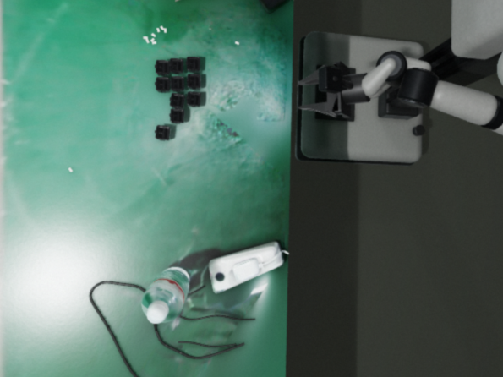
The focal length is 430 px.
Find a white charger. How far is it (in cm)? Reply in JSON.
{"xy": [243, 267], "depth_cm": 91.4}
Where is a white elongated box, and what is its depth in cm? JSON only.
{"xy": [223, 273], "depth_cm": 92.0}
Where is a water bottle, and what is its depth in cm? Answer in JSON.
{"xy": [173, 286], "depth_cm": 79.2}
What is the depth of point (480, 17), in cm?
77.8
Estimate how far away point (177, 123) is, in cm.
92.7
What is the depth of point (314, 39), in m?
1.572
